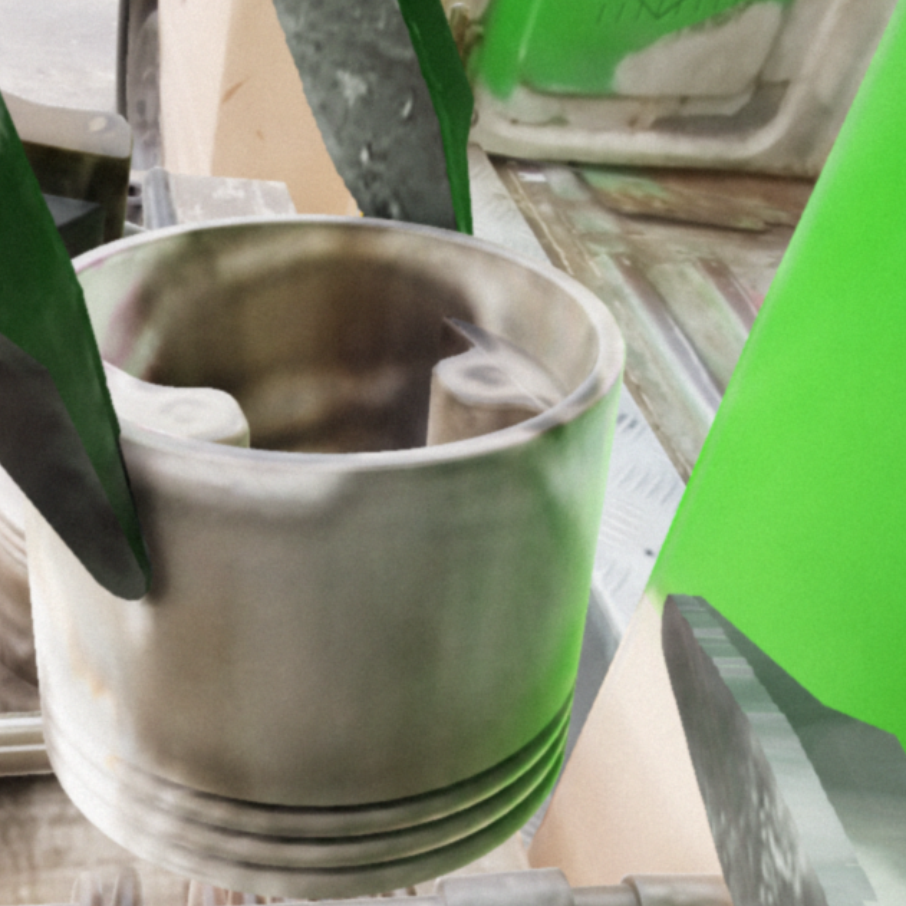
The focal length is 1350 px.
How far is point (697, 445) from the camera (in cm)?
73.1
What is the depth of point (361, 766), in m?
0.157
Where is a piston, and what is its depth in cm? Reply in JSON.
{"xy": [297, 550], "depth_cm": 14.2}
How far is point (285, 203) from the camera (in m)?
0.587
